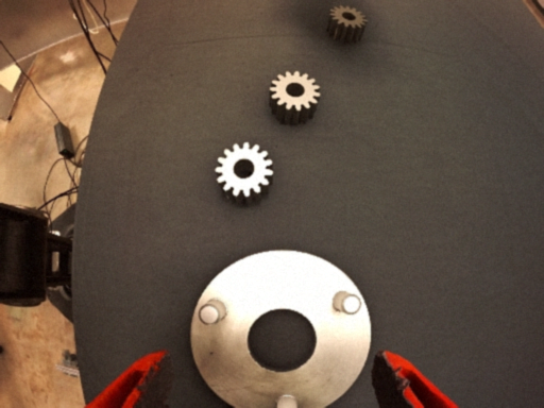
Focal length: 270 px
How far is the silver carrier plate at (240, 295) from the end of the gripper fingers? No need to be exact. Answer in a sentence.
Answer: I'd put it at 5 inches.
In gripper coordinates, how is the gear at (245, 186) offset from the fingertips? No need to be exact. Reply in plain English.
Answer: Roughly 1 inch to the left, 2 inches up and 5 inches forward.
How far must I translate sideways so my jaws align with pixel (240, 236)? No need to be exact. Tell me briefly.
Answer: From here, 1 inch to the left.
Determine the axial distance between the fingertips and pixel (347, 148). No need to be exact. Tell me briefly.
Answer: Roughly 7 inches.
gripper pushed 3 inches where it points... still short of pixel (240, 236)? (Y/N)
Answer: Y
